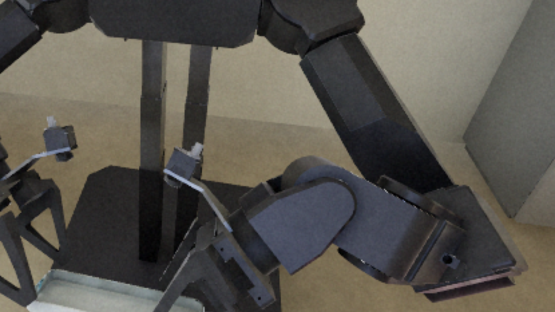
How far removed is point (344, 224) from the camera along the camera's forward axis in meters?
0.408

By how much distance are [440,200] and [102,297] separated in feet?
1.190

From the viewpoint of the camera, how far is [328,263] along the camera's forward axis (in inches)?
67.83

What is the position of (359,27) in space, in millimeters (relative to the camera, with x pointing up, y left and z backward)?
(181, -100, -679)

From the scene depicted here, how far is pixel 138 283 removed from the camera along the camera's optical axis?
3.985 feet

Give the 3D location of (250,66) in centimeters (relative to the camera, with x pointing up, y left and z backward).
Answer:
(39.1, 13.1, -201.5)

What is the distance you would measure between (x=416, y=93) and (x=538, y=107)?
0.404 metres

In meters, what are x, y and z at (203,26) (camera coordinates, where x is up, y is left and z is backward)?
(0.195, 0.111, -0.669)

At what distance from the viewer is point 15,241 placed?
13.58 inches

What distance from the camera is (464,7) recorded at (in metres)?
1.923

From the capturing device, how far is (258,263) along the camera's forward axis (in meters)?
0.414

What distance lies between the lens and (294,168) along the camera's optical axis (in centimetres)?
43.9

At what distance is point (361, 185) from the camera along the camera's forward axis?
415 mm

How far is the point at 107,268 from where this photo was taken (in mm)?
1218
